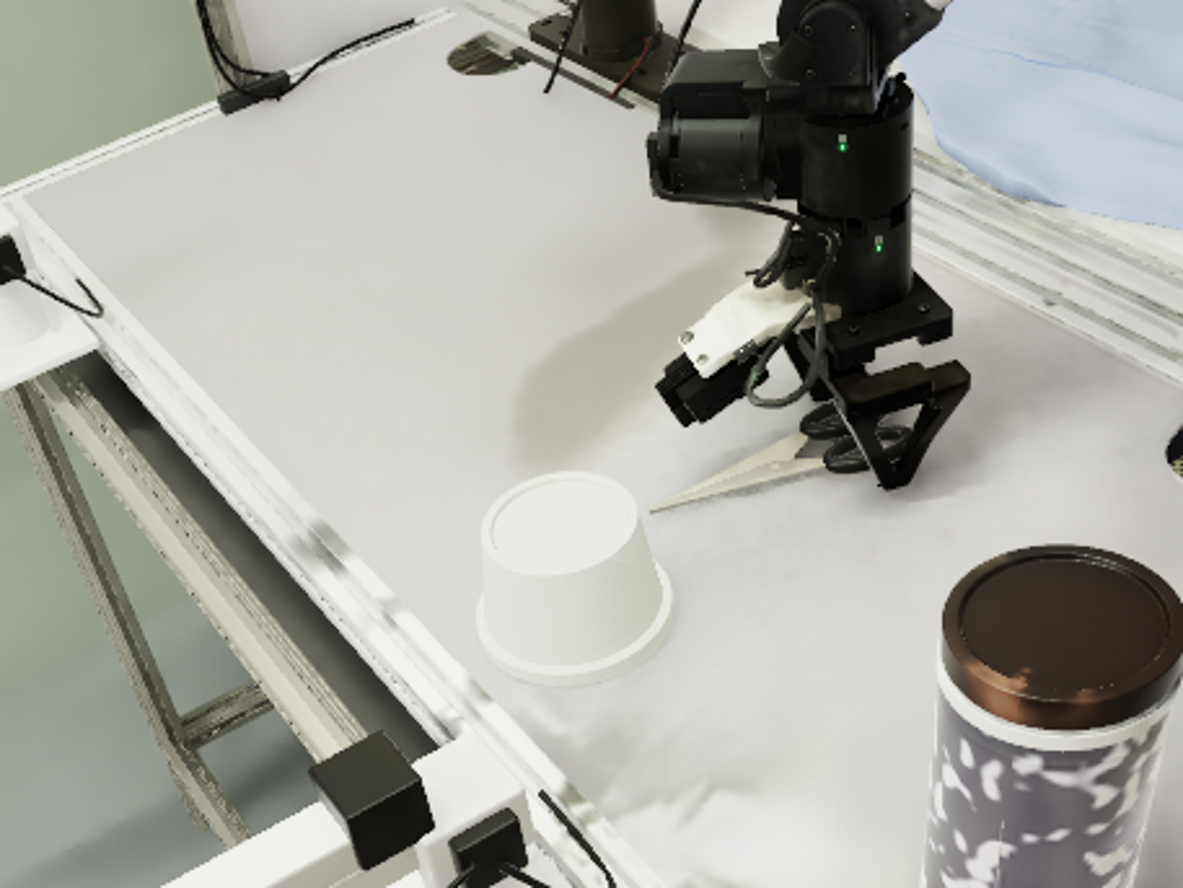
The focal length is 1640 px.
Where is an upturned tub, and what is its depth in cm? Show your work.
Location: (563, 622)
Edge pixels: (574, 471), (574, 686)
Span in the image = 686 - 471 = 215 px
Actual span ≈ 11.3 cm
Distance from the camera = focal length × actual span / span in the image = 1640 × 11.3 / 215 = 86.2 cm
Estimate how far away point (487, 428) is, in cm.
101.8
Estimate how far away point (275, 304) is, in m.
1.178
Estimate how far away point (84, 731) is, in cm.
205.3
